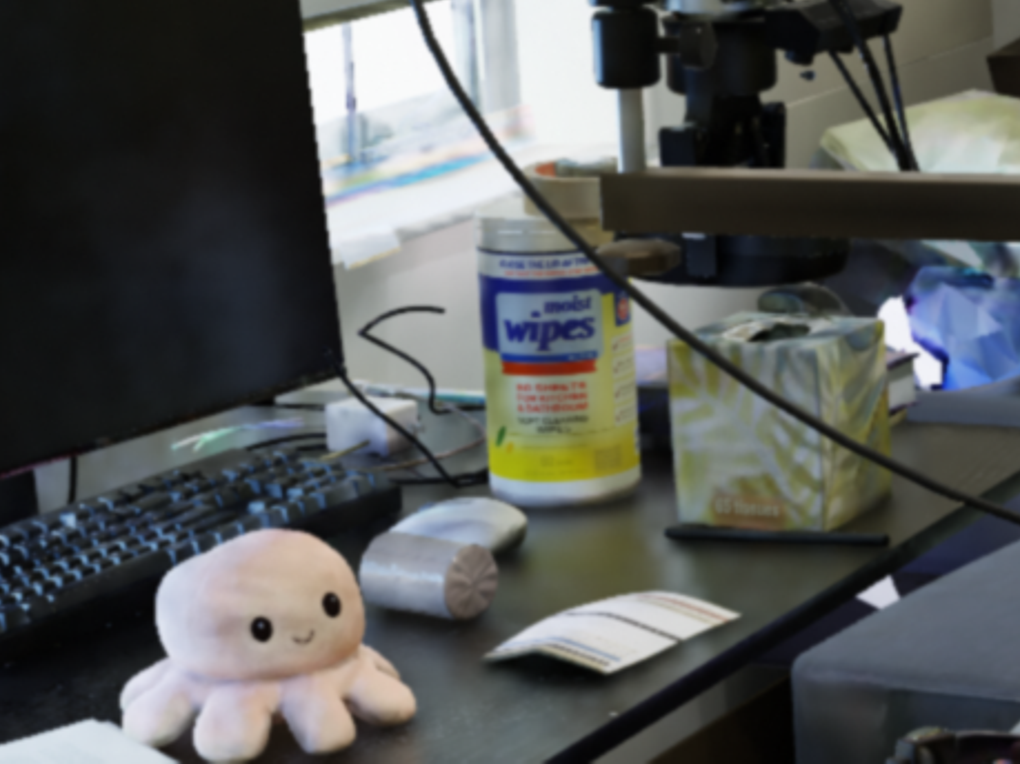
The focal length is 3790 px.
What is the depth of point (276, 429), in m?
2.998
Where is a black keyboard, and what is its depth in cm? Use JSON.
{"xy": [118, 576], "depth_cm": 244.8}
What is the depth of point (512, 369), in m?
2.669
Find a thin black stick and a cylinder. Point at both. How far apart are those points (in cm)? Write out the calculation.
Thin black stick: at (745, 536), depth ≈ 255.5 cm
Cylinder: at (461, 591), depth ≈ 239.3 cm
Gap across the image ≈ 18.3 cm
Depth gap = 255.5 - 239.3 = 16.2 cm
Straight-line distance = √(gap across the image² + depth gap²) = √(18.3² + 16.2²) = 24.4 cm
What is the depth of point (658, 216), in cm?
145.1
